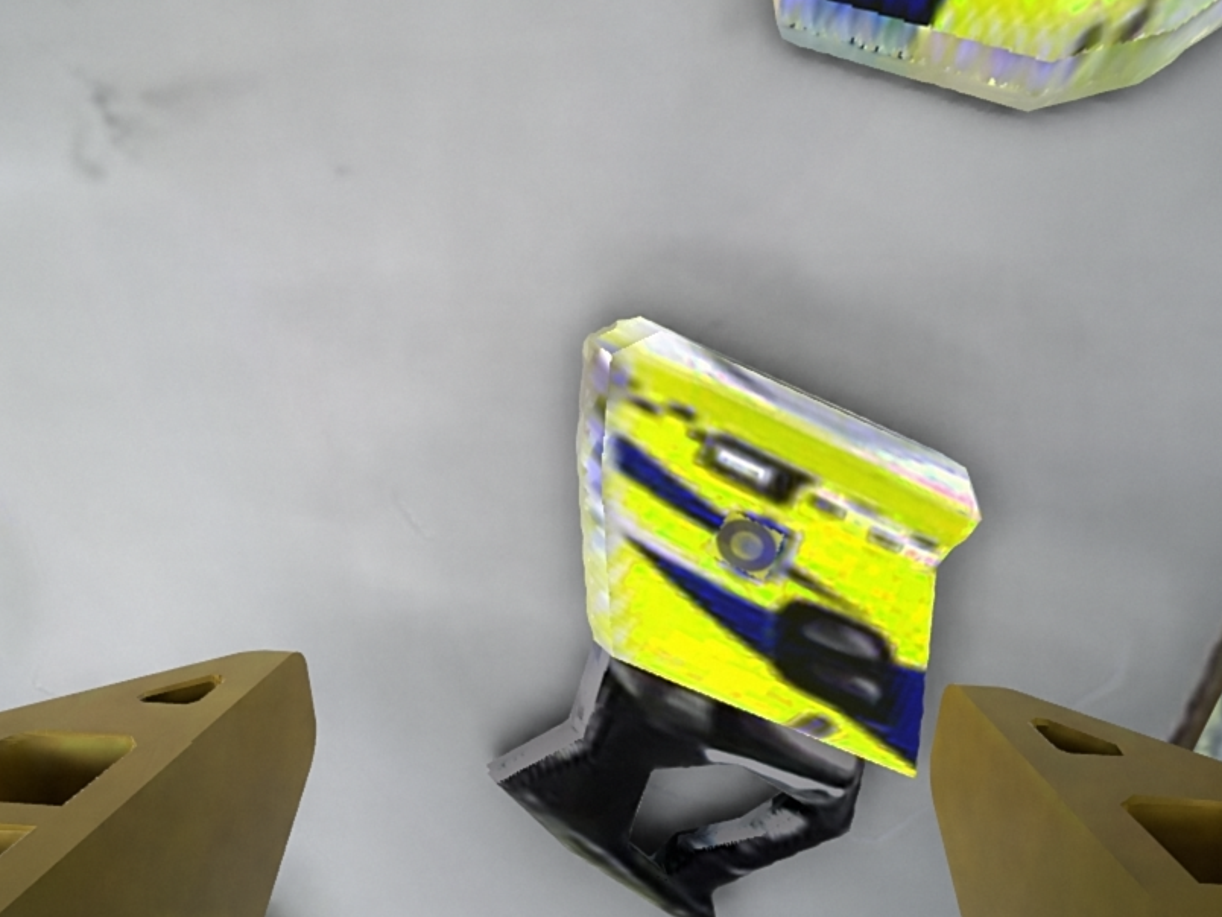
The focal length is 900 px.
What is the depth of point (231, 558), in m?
0.140
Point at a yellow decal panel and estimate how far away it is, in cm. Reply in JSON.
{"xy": [743, 536], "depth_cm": 10.8}
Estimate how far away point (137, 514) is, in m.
0.141
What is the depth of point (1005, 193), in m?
0.106
